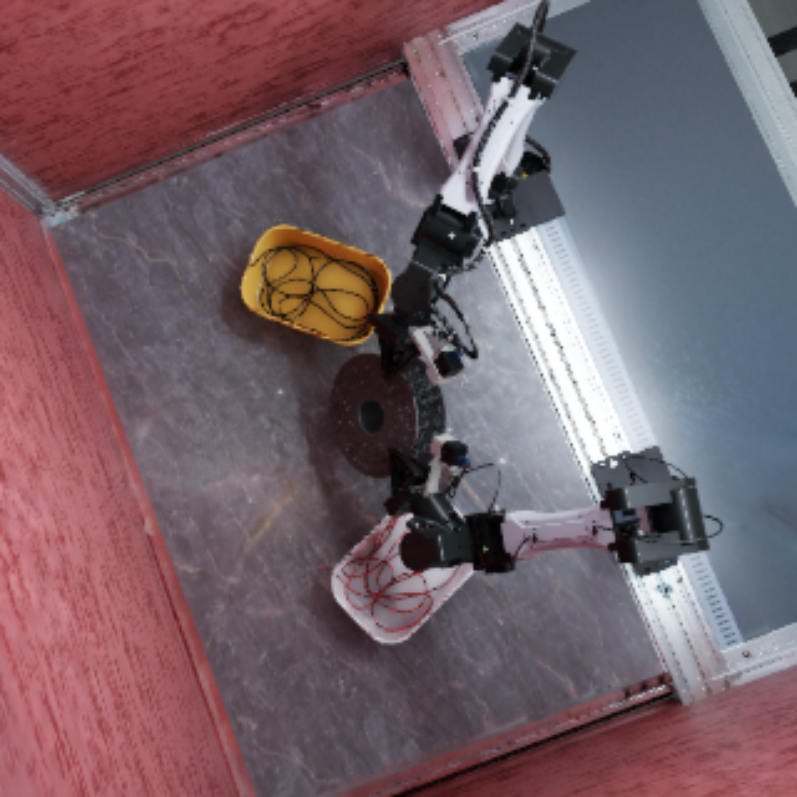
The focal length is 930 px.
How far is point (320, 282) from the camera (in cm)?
164.9
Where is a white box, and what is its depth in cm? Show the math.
Pixel: (439, 576)
Opposite edges: (361, 539), (434, 612)
Apparent size = √((434 - 361)² + (612 - 539)²) = 103 px
True size ≈ 16.5 cm
Depth = focal length · true size / apparent size = 930 · 16.5 / 103 = 149.0 cm
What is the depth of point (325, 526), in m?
1.60
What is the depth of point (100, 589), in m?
1.28
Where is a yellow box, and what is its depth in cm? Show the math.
Pixel: (290, 237)
Opposite edges: (299, 331), (332, 239)
Apparent size = √((332 - 299)² + (331 - 239)²) = 98 px
True size ≈ 16.8 cm
Depth = focal length · true size / apparent size = 930 · 16.8 / 98 = 159.4 cm
